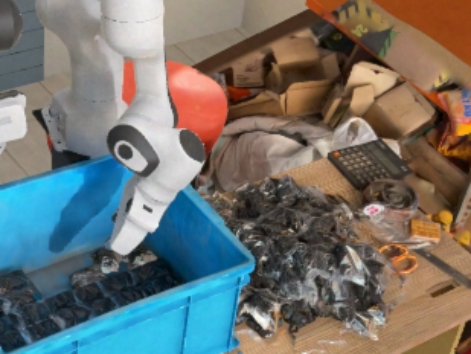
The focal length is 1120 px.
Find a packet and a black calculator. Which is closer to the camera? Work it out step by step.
Packet: at (336, 308), depth ≈ 240.8 cm
Black calculator: at (380, 162), depth ≈ 284.7 cm
Comparison: 240.8 < 284.7
Closer: packet
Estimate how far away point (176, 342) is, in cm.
218.6
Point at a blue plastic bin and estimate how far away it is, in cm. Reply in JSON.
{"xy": [203, 310], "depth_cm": 217.2}
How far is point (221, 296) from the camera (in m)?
2.179
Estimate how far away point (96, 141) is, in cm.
242.3
